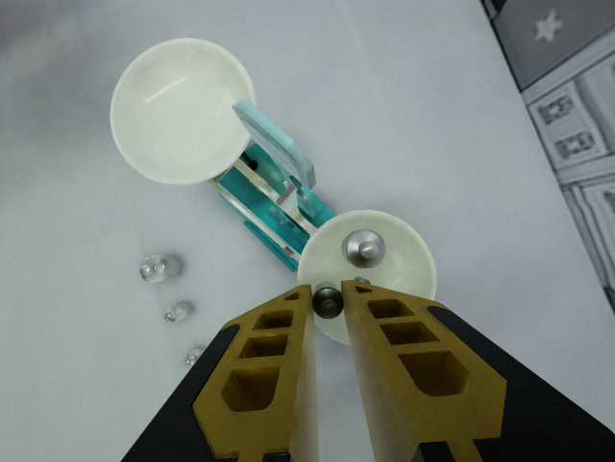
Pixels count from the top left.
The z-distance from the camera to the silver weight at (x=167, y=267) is 182 millimetres.
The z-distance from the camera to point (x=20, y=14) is 224 millimetres.
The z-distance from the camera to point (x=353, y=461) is 184 millimetres.
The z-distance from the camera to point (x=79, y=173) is 211 millimetres.
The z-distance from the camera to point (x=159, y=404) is 195 millimetres.
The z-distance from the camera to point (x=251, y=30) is 210 millimetres.
